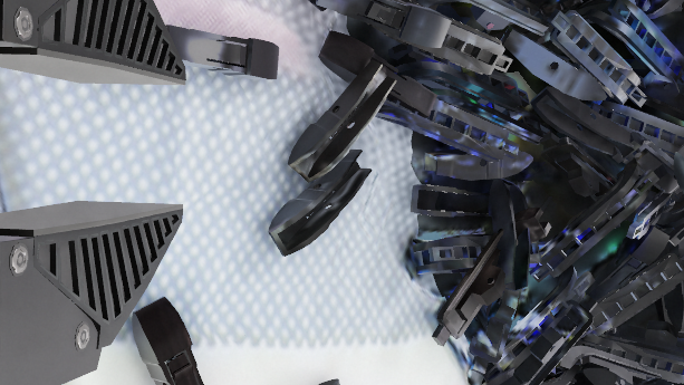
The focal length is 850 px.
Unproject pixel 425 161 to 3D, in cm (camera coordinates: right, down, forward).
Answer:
(3.8, -1.4, 37.7)

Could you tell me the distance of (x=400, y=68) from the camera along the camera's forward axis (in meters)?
0.35

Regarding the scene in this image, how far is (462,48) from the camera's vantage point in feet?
1.15

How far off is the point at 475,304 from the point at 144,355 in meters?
0.15

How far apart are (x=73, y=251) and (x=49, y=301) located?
11 millimetres

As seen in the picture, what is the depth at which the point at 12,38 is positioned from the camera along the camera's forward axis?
138 millimetres

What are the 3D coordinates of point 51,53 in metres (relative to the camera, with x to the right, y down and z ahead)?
(-0.050, -0.024, 0.150)

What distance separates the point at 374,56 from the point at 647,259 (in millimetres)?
193

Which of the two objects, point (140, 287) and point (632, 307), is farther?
point (632, 307)

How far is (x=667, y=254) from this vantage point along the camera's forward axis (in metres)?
0.44

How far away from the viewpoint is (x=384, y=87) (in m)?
0.34

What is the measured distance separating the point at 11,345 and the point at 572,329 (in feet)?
1.08

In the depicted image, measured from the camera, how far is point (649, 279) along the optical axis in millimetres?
439

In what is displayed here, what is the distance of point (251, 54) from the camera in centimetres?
30.2

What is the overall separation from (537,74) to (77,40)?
9.97 inches

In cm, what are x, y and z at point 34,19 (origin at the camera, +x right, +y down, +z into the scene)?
(-5.1, -2.9, 14.4)

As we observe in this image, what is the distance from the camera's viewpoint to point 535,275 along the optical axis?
0.41 m

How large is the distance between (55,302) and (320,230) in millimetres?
176

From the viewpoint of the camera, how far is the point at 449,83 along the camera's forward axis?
0.35 m
